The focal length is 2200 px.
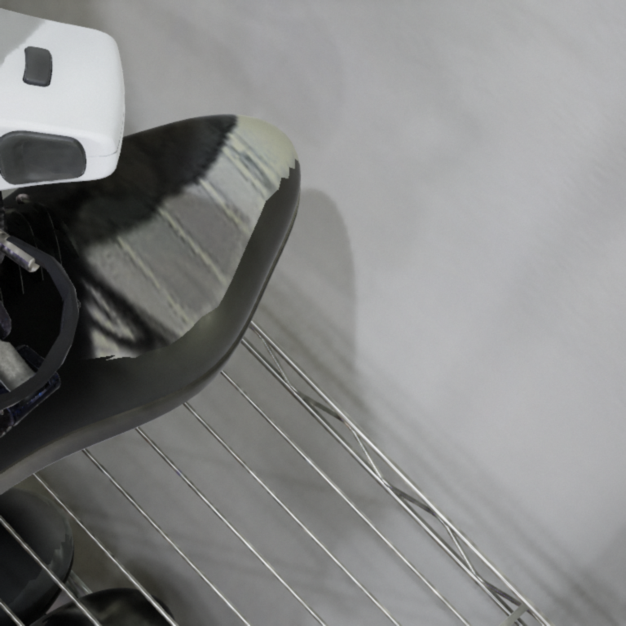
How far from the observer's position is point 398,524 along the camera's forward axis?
4.241ft

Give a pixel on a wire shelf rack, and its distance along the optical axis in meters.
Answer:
[456,558], 1.181 meters

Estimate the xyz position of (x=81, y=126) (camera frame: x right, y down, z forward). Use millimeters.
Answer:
(-81, -65, 769)

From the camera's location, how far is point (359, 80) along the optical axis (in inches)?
42.86

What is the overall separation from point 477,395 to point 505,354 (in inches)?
1.79

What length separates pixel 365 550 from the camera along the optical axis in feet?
4.381

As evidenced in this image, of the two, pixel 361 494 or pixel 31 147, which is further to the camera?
pixel 361 494

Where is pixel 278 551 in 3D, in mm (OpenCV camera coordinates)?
(-22, 153, 1411)

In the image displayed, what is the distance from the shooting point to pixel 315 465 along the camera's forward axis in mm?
1164

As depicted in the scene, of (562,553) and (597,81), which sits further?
(562,553)

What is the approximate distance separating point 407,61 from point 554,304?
14.0cm

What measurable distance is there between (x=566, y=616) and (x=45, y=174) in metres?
0.550

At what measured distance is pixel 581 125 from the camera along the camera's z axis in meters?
0.996

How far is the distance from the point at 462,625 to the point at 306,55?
1.261ft

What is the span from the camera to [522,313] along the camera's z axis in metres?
1.102

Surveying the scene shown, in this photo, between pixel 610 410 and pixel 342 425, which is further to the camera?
pixel 342 425

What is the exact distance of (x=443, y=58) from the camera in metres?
1.036

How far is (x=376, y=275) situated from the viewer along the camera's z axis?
1.171m
